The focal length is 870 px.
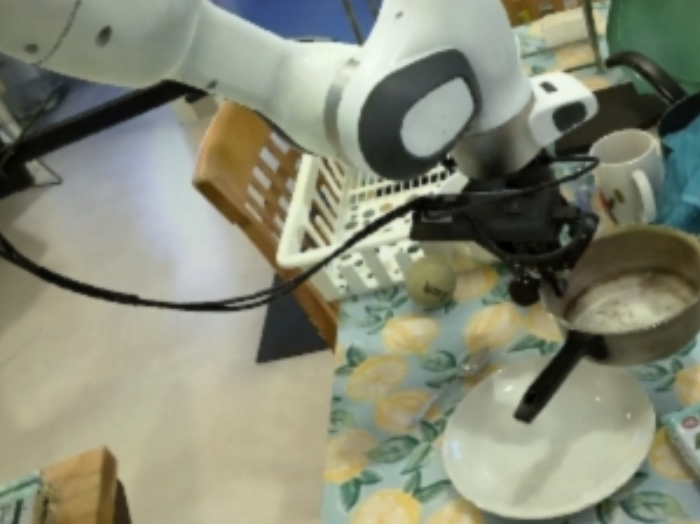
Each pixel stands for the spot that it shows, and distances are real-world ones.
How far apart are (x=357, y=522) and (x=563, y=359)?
0.959ft

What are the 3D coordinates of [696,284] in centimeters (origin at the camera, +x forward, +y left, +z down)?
(84.4, -34.5, 2.2)

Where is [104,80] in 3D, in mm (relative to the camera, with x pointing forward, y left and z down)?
(557, 149, -110)

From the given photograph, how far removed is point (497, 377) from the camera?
95.4cm

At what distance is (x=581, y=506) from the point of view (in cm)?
77.3

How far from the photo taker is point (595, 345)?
0.78 m

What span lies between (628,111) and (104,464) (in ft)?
2.98

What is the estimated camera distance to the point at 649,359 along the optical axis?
0.78m

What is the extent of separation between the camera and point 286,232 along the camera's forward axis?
1222 millimetres

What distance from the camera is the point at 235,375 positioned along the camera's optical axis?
2466 mm

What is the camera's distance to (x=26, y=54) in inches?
20.77

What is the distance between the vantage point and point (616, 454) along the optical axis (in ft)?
2.72

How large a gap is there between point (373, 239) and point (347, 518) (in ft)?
1.23

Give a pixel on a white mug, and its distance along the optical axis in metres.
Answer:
(621,202), 1.106 metres

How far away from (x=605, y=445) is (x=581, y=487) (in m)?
0.06
